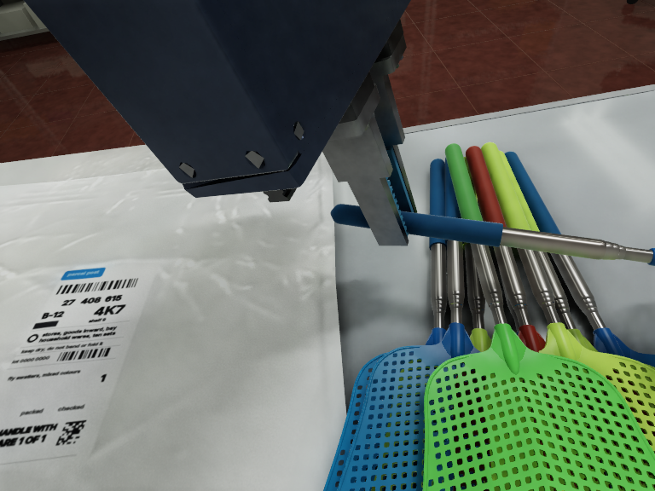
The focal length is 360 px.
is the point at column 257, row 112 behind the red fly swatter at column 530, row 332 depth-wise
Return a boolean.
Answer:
false
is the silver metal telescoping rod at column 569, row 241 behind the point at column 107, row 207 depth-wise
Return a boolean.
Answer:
false
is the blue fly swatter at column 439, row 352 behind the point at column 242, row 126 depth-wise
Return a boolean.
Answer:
true
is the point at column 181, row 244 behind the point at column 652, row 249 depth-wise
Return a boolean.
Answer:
true
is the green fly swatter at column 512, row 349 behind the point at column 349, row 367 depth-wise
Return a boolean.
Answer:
false
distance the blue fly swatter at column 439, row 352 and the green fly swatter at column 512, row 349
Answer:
about 1.4 in
